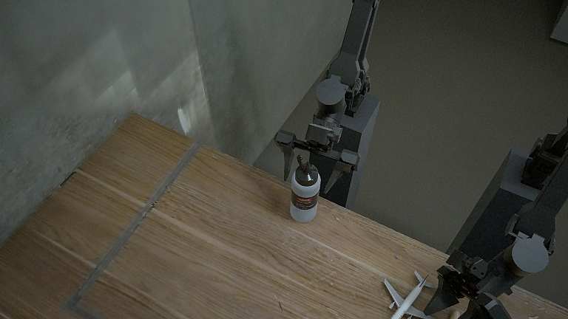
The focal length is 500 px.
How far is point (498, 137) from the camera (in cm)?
242.9
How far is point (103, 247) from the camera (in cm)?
110.6
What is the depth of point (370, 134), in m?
1.48
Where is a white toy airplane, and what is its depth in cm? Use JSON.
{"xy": [404, 309], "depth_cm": 101.3}
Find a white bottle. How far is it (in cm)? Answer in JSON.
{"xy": [306, 203], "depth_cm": 107.7}
